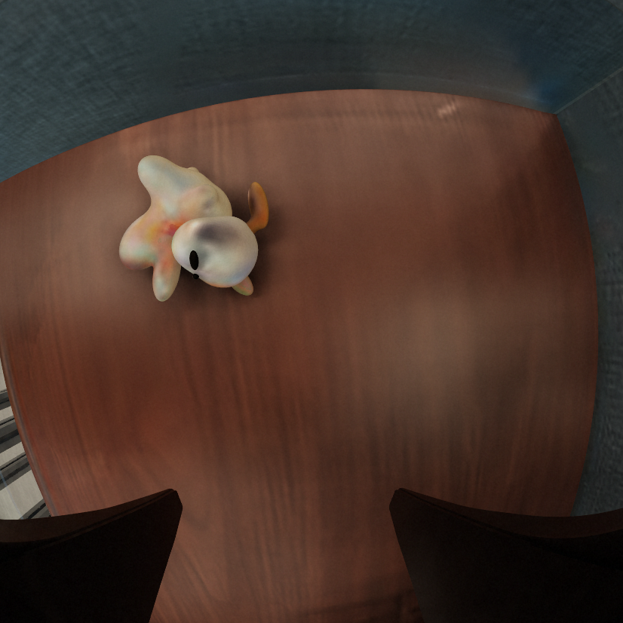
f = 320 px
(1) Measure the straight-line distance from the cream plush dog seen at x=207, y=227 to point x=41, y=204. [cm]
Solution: 12.4
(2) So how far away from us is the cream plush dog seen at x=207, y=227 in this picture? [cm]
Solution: 11.1
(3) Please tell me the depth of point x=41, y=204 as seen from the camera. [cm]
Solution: 13.2
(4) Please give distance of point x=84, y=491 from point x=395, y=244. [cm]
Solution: 22.9
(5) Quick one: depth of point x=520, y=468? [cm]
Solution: 16.1
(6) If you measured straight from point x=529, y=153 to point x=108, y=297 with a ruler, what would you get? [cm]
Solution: 25.7
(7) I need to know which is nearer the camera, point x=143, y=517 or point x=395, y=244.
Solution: point x=143, y=517
